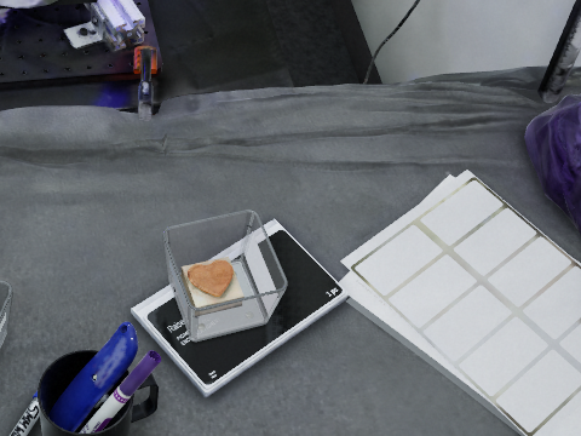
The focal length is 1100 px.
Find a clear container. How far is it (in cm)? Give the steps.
Position in the image: (210, 236)
Edges: (212, 216), (240, 330)
Size in pixels = sqrt((240 - 212)^2 + (330 - 216)^2) = 117 px
Actual size: about 11.7 cm
Distance = focal length * actual size / size in pixels = 1100 * 11.7 / 117 = 110.0 cm
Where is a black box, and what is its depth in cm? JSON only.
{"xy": [207, 368], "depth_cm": 108.1}
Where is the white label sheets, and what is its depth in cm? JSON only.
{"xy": [459, 270], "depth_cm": 120.5}
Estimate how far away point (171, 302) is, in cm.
112.1
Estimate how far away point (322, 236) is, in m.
1.22
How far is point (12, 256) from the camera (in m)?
1.16
